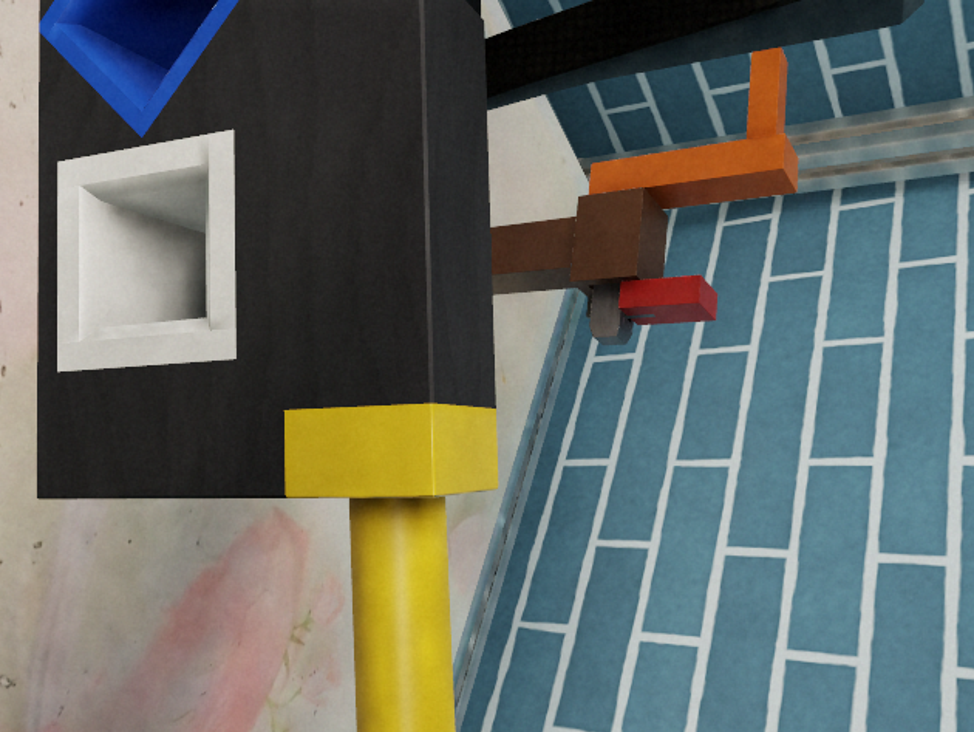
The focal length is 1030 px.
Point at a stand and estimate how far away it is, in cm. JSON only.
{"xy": [606, 231], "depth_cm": 43.3}
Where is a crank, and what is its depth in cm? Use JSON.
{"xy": [667, 178], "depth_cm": 43.0}
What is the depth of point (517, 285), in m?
0.472
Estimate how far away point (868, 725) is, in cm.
51.7
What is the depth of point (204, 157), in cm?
9.9
